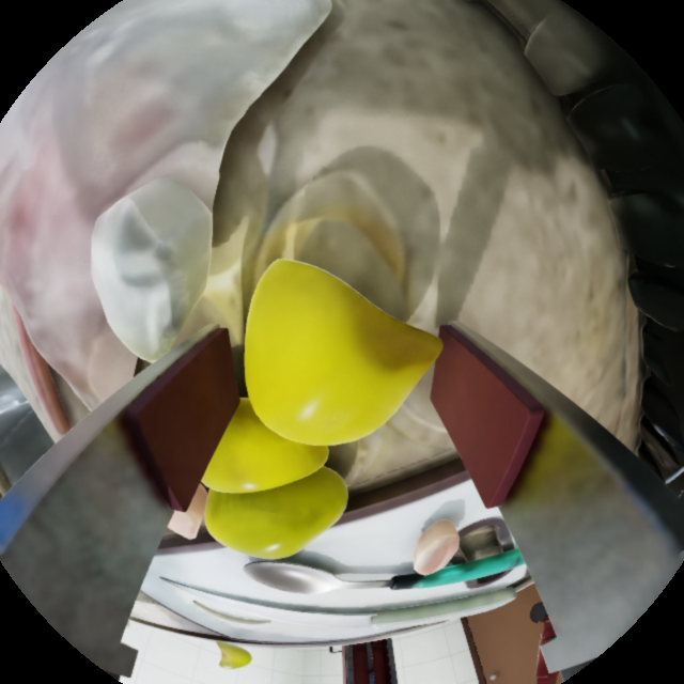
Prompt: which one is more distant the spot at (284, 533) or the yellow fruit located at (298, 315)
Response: The spot at (284, 533)

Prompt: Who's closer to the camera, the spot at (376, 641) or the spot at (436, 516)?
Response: The spot at (436, 516)

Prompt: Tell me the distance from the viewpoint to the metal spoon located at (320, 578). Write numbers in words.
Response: Twelve centimetres

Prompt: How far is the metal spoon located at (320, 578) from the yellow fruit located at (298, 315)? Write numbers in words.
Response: Fifteen centimetres

